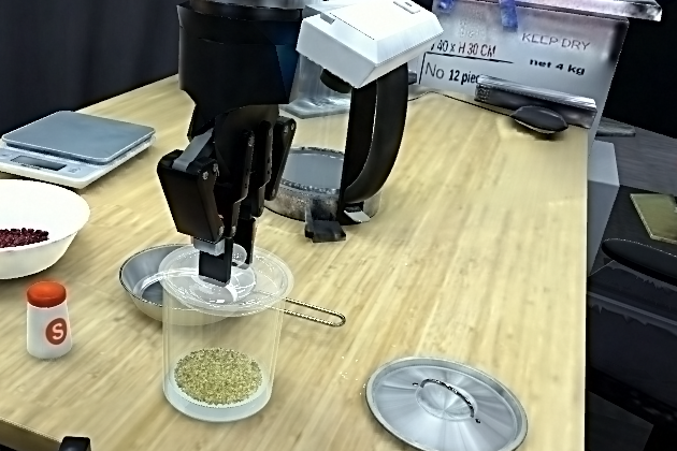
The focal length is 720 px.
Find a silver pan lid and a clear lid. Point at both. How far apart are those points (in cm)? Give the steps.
Silver pan lid: pixel (485, 418), depth ≈ 53.3 cm
Clear lid: pixel (248, 290), depth ≈ 47.3 cm
Difference across the image ≈ 19.7 cm
Depth difference = 53.3 - 47.3 = 6.0 cm
Total distance = √(difference across the image² + depth difference²) = √(19.7² + 6.0²) = 20.6 cm
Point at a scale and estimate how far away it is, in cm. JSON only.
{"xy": [78, 155], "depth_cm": 86.7}
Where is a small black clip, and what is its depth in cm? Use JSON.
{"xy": [315, 233], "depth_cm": 77.6}
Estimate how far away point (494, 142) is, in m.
1.199
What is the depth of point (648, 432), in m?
1.760
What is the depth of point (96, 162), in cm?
87.0
